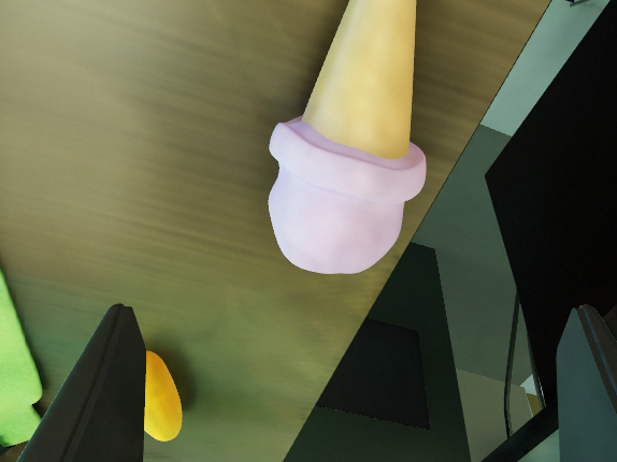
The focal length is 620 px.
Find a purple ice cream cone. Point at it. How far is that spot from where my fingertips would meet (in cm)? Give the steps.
Where the fingertips would meet: at (351, 329), depth ≈ 9.4 cm
Purple ice cream cone: at (336, 226), depth ≈ 15.0 cm
Forward = object depth − fingertip depth = 15.0 − 9.4 = 5.6 cm
Right of the fingertips ≈ -0.2 cm
Down from the fingertips ≈ -1.6 cm
Straight-line distance = √(forward² + right² + down²) = √(5.6² + (-0.2)² + (-1.6)²) = 5.8 cm
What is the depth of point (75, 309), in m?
0.229
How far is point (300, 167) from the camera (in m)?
0.144
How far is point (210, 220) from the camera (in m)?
0.201
